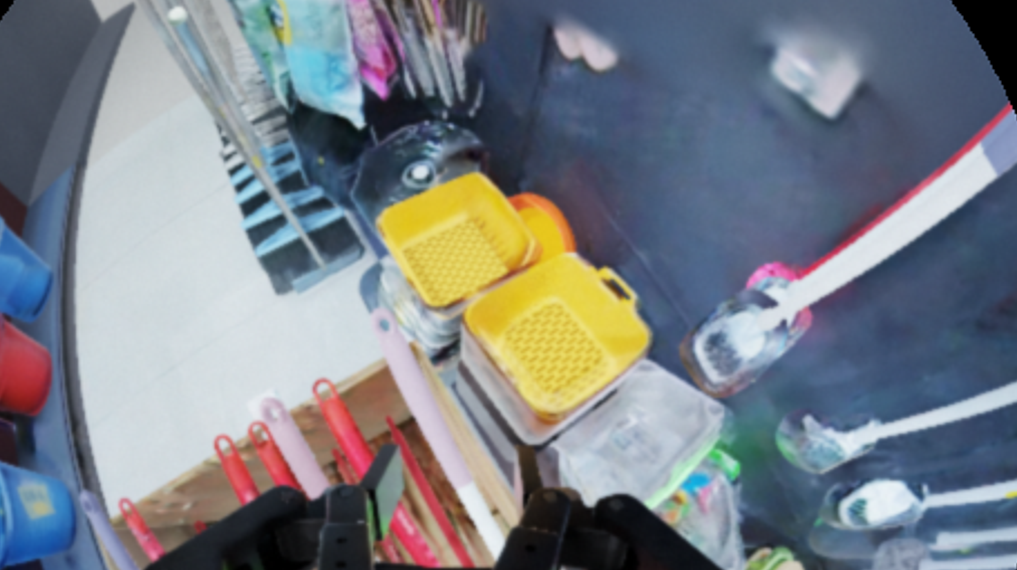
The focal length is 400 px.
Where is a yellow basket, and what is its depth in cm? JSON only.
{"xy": [573, 345], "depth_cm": 60.7}
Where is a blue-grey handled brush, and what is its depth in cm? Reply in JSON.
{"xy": [738, 354], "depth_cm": 33.2}
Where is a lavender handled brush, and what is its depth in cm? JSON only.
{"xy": [90, 510], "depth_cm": 22.2}
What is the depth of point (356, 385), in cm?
31.8
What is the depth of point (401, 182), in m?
0.783
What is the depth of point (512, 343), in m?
0.603
